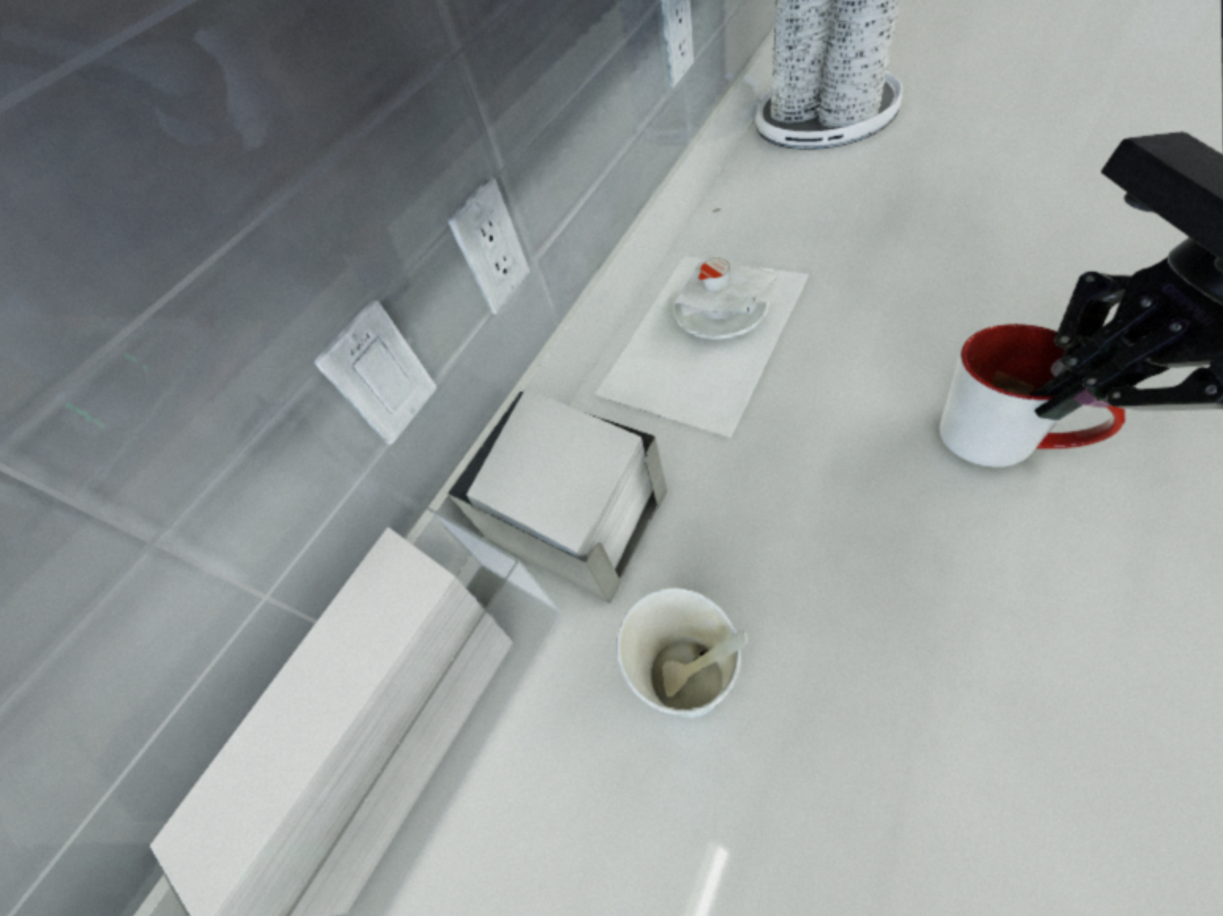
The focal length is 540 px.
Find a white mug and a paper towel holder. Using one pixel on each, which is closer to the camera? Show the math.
White mug: pixel (1026, 351), depth ≈ 49.0 cm
Paper towel holder: pixel (392, 822), depth ≈ 40.4 cm
Depths: 40.4 < 49.0
Answer: paper towel holder
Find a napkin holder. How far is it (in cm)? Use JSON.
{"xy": [601, 577], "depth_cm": 49.8}
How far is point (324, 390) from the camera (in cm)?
41.1
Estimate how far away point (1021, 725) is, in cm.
40.4
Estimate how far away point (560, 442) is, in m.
0.526
